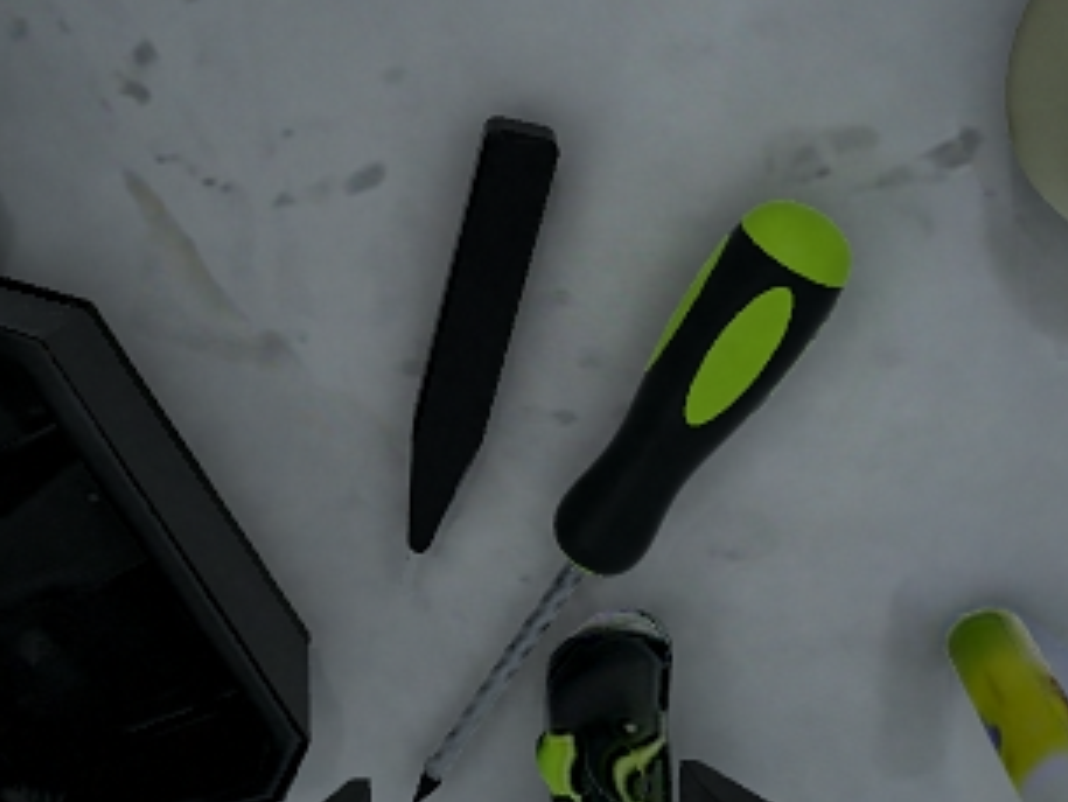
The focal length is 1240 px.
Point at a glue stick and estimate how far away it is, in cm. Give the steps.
Pixel: (1010, 716)
Opposite edges: (982, 724), (1060, 685)
Span in the image = √((1060 - 982)² + (724 - 685)²) = 87 px
Real span ≈ 2.1 cm
Depth = focal length · real span / span in the image = 1240 · 2.1 / 87 = 29.9 cm
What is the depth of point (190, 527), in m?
0.282
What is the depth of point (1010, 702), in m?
0.297
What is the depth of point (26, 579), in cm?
28.9
